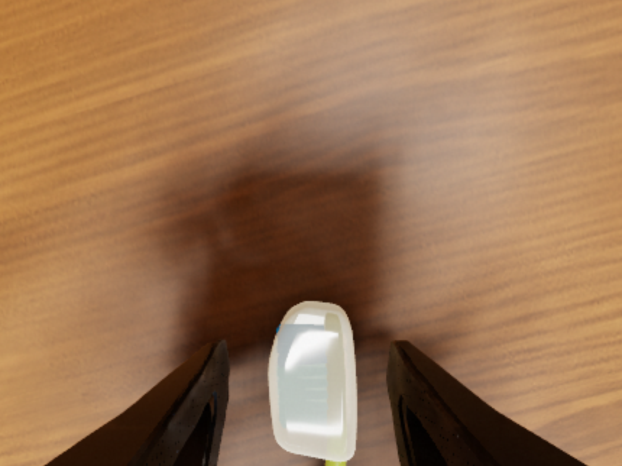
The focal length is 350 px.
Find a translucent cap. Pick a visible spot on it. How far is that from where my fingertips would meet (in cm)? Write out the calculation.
Where the fingertips would meet: pixel (307, 360), depth: about 9.2 cm
Translucent cap: pixel (305, 371), depth: about 8.3 cm
Forward = object depth - fingertip depth = 8.3 - 9.2 = -0.9 cm
Right of the fingertips: about 0.0 cm
Down from the fingertips: about 0.0 cm
Straight-line distance = sqrt(forward^2 + right^2 + down^2) = sqrt((-0.9)^2 + 0.0^2 + 0.0^2) = 0.9 cm
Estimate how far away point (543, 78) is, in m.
0.095
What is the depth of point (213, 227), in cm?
10.0
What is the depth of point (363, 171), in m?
0.098
